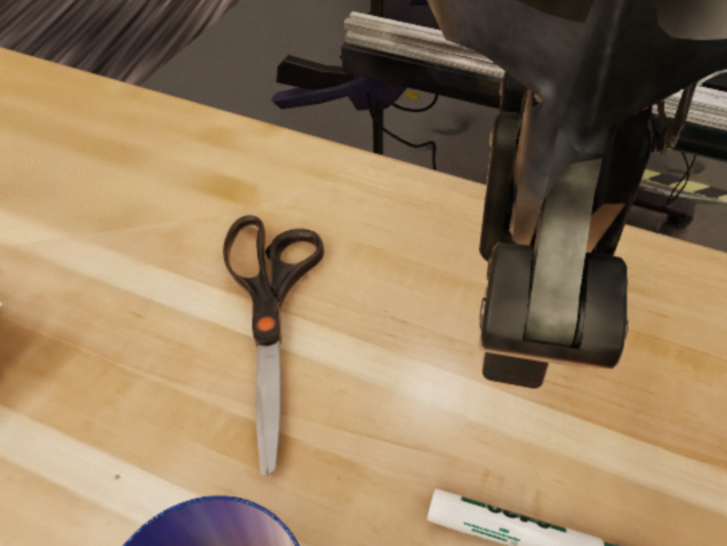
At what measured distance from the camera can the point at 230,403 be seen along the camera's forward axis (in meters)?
0.387

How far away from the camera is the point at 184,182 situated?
0.516 metres

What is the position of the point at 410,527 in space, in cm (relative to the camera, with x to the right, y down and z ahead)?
(2.6, 14.0, 33.4)

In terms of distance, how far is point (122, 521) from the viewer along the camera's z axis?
0.343 meters

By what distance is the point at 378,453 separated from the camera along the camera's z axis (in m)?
0.362

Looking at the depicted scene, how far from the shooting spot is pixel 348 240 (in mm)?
469

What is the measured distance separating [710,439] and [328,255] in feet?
0.909

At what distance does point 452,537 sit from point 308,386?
0.126 m

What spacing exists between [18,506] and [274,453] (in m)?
0.145

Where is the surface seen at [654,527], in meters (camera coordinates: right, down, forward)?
(0.159, 0.140, 0.329)

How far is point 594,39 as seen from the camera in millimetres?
103

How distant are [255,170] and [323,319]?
16.4 centimetres

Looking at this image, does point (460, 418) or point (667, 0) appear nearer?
point (667, 0)

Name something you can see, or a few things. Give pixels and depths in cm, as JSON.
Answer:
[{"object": "black scissors", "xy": [262, 301], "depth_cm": 41.9}, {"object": "white marker", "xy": [504, 529], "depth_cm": 31.5}]

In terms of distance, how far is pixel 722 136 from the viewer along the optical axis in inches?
23.96

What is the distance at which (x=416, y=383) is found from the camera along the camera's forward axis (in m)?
0.390

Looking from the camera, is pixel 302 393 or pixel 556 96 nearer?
pixel 556 96

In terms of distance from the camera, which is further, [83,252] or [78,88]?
[78,88]
